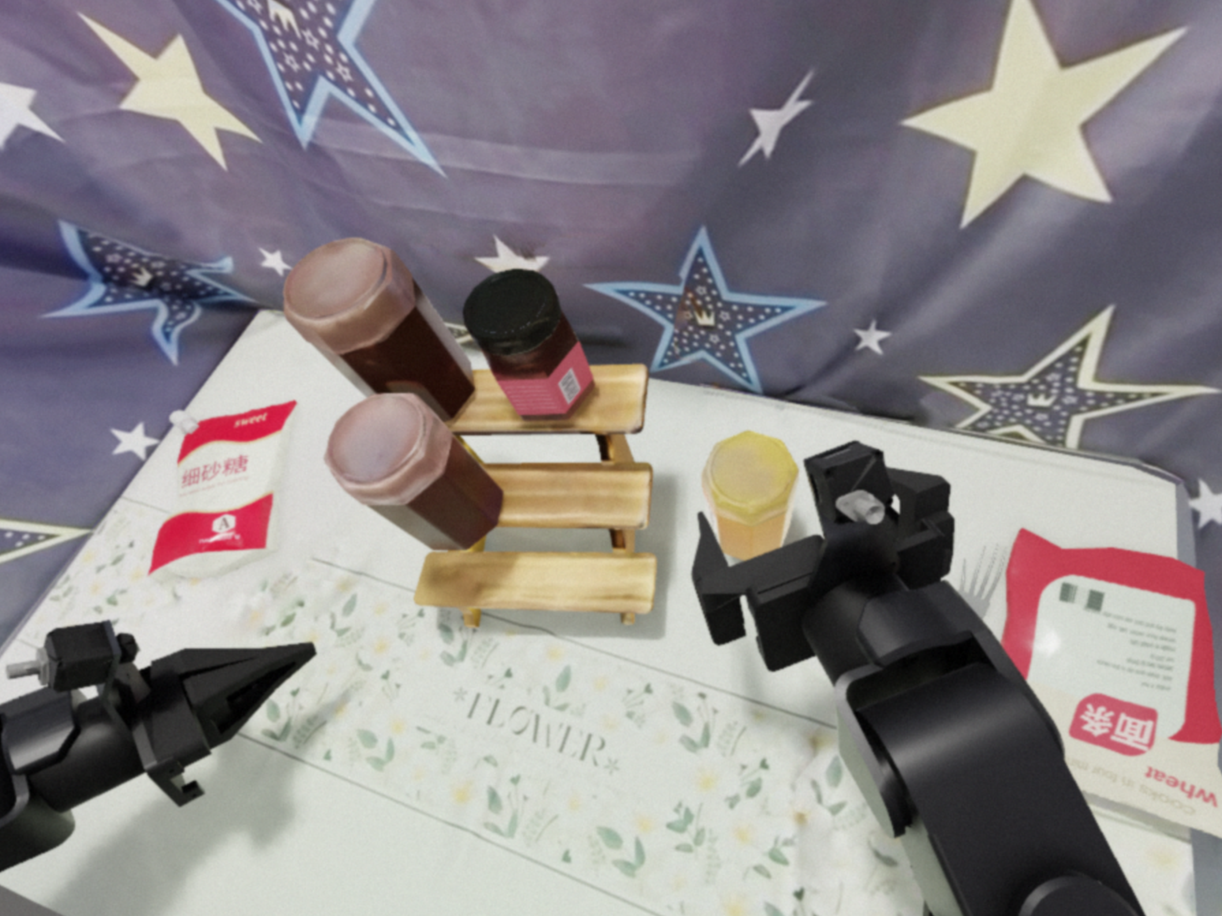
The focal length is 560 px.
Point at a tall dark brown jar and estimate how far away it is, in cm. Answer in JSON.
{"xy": [428, 370], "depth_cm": 36.1}
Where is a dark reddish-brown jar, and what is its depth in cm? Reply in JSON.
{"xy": [447, 520], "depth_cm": 37.3}
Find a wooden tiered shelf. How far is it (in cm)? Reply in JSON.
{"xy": [593, 582], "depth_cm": 44.6}
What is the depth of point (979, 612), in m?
0.445
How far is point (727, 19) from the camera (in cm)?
27.4
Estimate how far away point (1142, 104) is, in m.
0.256
